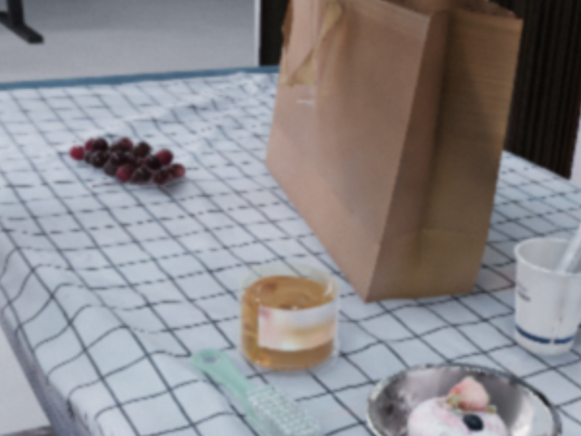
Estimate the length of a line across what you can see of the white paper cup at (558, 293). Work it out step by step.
True span ≈ 10.4 cm
Opposite edges: (558, 239), (558, 354)
Span in pixels = 354 − 239 = 115 px
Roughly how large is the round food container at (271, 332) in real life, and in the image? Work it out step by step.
True span ≈ 7.9 cm
Opposite edges: (237, 313), (337, 313)
Span in pixels = 337 − 237 = 100 px
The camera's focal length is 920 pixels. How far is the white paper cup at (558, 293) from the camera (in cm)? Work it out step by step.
Depth = focal length × true span / span in pixels = 920 × 10.4 / 115 = 83.2 cm
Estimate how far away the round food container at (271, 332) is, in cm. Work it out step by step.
Depth = focal length × true span / span in pixels = 920 × 7.9 / 100 = 72.7 cm
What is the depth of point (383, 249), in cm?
84.7
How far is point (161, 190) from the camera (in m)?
1.079
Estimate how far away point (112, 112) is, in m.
1.326
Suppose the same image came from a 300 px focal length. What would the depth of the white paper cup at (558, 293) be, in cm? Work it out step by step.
Depth = focal length × true span / span in pixels = 300 × 10.4 / 115 = 27.1 cm
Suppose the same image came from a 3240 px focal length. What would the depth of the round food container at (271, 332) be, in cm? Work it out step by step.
Depth = focal length × true span / span in pixels = 3240 × 7.9 / 100 = 256.0 cm
